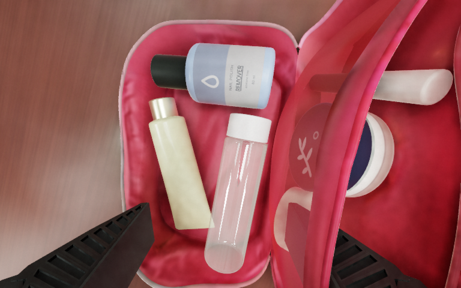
**The clear bottle at (231, 221): still ahead of the fingertips after they advance 3 cm in the direction they face?**
No.

**What's the sideways correction so the jaws line up with the beige squeeze tube at (189, 181), in cm?**
Left by 3.1 cm.

**how much up/down does the arm need to go, in the tool frame, to face the blue bottle at (216, 65) straight on
Measure in cm.**
Up by 9.3 cm.

**if the hand moves 7 cm straight ahead, does it still fall short of the beige squeeze tube at (189, 181)**
No.

**How far forward, along the gripper's axis, is the blue bottle at (216, 65) from the tips of the jaws, in cm?**
Roughly 2.9 cm.

**Would a move to the left bring the gripper in line with the point at (42, 40)?**
Yes.

**Does the TCP fall short of the point at (122, 132) after 2.7 cm along its heading?**
Yes.

**Tell me how to nudge the arm so it's aiming right at the clear bottle at (231, 221). Measure in cm.**
Right by 0.7 cm, down by 2.1 cm.

